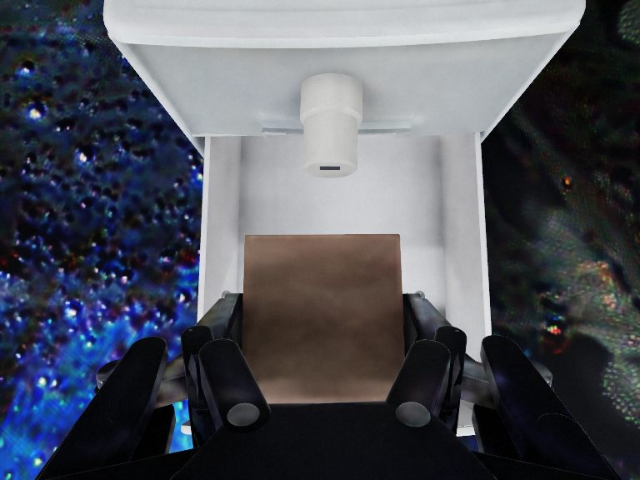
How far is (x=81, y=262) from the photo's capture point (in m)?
0.357

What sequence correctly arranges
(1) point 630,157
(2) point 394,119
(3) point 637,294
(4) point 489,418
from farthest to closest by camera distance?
(1) point 630,157 > (3) point 637,294 > (2) point 394,119 > (4) point 489,418

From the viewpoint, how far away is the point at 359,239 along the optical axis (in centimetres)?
17.5

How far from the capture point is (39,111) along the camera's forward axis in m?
0.378

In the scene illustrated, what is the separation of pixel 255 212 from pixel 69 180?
145 millimetres

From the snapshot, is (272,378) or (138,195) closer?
(272,378)

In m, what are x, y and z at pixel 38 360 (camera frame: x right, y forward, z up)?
(-0.199, 0.346, -0.085)

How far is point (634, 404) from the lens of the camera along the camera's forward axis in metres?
0.325

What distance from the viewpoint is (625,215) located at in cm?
35.3

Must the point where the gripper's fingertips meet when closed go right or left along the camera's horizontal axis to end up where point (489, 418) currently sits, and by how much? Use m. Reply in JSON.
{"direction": "right", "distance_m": 0.048}

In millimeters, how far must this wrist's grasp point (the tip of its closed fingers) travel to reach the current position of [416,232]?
171

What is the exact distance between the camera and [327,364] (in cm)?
16.7

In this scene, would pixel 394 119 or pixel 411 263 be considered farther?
pixel 411 263

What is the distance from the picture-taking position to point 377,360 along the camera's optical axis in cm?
16.7

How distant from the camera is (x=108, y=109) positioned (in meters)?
0.377

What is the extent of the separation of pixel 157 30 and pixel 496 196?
266 millimetres

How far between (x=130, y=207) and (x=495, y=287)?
272 millimetres

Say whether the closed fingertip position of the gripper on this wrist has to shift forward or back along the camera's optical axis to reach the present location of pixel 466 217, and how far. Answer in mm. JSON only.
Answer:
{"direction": "forward", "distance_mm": 92}

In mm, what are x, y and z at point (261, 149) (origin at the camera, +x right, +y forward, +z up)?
(-43, 360, 67)

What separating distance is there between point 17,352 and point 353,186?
0.267 meters

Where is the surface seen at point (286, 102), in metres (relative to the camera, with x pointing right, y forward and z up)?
(-0.015, 0.224, 0.063)

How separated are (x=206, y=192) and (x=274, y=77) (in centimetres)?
8.8

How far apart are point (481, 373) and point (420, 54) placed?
11.7cm

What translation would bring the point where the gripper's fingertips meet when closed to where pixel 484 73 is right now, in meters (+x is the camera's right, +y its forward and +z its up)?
(0.066, 0.008, 0.094)

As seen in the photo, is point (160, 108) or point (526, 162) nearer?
point (526, 162)

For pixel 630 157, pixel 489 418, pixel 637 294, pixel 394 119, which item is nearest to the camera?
pixel 489 418

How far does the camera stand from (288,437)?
0.088m
